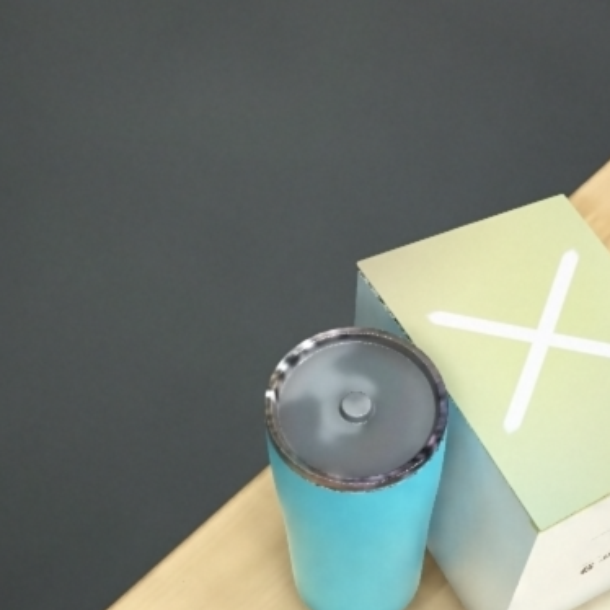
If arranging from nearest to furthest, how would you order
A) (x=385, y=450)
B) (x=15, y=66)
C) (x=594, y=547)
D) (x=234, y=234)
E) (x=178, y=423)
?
1. (x=385, y=450)
2. (x=594, y=547)
3. (x=178, y=423)
4. (x=234, y=234)
5. (x=15, y=66)

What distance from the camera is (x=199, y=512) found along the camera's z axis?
2.206 m

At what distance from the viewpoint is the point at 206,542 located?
1067mm

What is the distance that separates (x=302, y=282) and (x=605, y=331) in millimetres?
1447

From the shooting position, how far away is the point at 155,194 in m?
2.463

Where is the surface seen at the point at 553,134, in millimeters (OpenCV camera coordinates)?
(326, -223, 2518)

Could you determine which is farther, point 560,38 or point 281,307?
point 560,38

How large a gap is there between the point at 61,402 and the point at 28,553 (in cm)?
20.2

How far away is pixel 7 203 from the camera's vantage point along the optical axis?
2456 mm

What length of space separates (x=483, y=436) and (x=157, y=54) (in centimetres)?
174.7

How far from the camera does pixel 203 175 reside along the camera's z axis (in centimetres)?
248.1

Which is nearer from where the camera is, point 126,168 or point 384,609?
point 384,609

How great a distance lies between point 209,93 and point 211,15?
139mm

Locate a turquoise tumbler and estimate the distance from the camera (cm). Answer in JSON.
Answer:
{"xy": [361, 543], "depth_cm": 93.7}

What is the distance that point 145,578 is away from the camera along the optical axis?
105.5 centimetres

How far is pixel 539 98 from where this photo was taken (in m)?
2.552

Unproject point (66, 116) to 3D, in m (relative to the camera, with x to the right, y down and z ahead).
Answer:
(-0.314, -0.247, 2.535)

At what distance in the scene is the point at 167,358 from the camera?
7.625ft
